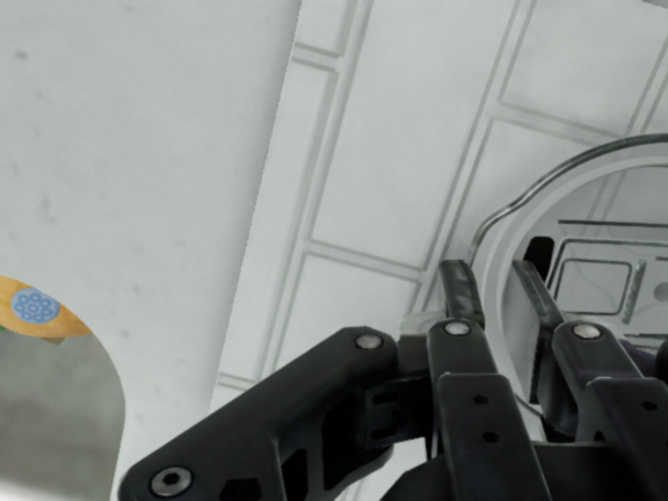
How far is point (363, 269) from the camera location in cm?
17.4

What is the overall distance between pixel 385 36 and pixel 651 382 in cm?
9.7

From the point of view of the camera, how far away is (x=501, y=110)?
0.155 meters

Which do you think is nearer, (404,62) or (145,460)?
(145,460)

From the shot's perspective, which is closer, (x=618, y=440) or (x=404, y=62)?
(x=618, y=440)

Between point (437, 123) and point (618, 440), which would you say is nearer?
point (618, 440)

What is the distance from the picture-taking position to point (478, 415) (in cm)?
9.3

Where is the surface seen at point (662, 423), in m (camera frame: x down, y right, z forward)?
(0.025, 0.048, 0.090)

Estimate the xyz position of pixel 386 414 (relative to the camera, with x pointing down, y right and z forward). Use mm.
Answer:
(32, 10, 121)

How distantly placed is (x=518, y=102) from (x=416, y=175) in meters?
0.031

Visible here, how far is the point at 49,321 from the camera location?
283 mm

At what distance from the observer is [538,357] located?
13.6cm

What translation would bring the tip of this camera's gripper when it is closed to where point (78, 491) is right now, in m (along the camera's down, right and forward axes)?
(0.148, -0.210, 0.248)

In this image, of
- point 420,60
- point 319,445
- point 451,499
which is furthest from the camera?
point 420,60

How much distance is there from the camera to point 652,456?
0.084 meters

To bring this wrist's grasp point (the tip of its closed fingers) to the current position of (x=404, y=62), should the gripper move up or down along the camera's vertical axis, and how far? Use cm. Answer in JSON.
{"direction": "up", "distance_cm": 5.7}

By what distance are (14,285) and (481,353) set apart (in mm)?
230

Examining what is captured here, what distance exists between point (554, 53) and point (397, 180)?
49 millimetres

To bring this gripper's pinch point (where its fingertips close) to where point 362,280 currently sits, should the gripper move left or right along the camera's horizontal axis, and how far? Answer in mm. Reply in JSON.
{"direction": "left", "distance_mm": 33}

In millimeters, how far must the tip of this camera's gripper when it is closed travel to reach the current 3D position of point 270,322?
61

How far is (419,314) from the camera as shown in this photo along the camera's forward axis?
0.469ft

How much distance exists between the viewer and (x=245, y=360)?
0.617 feet

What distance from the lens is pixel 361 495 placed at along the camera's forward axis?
205mm

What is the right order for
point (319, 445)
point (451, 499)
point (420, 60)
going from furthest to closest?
point (420, 60), point (319, 445), point (451, 499)

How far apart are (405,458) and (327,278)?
0.219 feet

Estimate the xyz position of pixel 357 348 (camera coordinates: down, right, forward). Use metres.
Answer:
(0.019, 0.005, 0.120)

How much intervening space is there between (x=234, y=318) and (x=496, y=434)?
0.108 meters
